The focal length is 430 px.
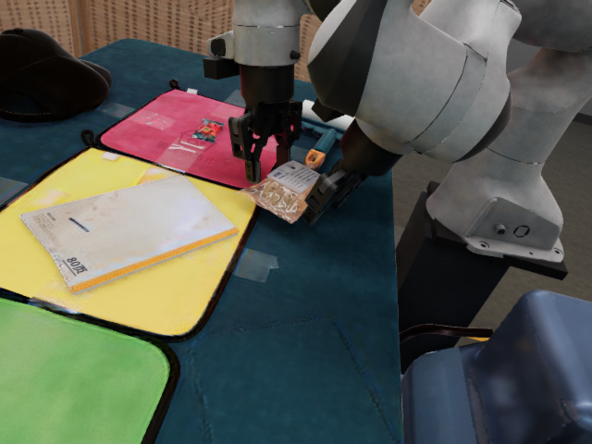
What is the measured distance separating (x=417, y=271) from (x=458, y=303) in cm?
9.9

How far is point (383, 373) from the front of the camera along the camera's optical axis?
45.1 cm

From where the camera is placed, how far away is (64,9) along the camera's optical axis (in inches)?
42.94

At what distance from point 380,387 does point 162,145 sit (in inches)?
20.09

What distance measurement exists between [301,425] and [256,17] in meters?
0.454

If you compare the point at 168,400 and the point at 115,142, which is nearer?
the point at 168,400

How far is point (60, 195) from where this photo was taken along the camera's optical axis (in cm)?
56.6

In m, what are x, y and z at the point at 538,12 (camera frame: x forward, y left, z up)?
(0.457, -0.260, 0.224)

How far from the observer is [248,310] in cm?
48.2

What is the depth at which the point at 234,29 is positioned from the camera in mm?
543

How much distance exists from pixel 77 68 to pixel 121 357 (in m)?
0.534

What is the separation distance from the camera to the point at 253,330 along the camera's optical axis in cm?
46.1

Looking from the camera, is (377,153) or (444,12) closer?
(444,12)

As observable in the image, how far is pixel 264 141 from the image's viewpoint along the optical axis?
1.980 ft

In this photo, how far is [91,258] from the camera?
484 millimetres

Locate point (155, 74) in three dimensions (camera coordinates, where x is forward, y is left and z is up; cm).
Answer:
(95.0, 31.0, 32.6)
